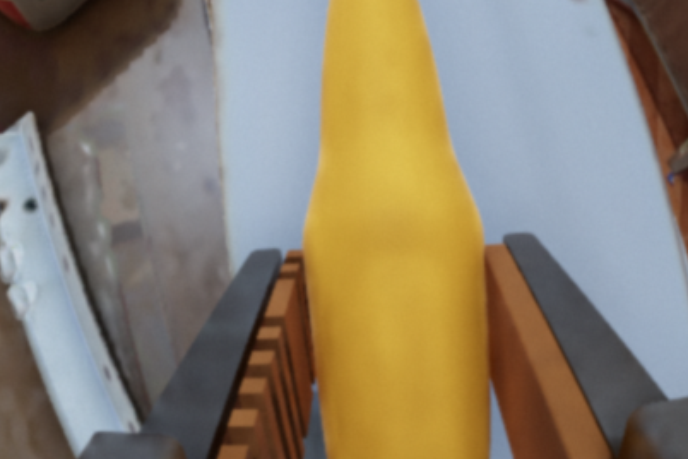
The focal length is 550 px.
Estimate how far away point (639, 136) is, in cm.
12.3
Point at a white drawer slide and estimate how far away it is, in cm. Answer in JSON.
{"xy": [74, 381], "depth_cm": 15.6}
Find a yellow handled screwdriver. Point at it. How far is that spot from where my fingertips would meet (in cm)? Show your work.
Where the fingertips would meet: at (395, 299), depth: about 7.1 cm
Yellow handled screwdriver: at (391, 180), depth: about 6.3 cm
Ahead = object depth - fingertip depth = 6.3 - 7.1 = -0.8 cm
Right of the fingertips: about -0.1 cm
Down from the fingertips: about -1.4 cm
Distance = sqrt(ahead^2 + right^2 + down^2) = sqrt((-0.8)^2 + (-0.1)^2 + (-1.4)^2) = 1.6 cm
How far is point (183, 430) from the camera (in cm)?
3.8
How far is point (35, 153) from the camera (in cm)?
16.6
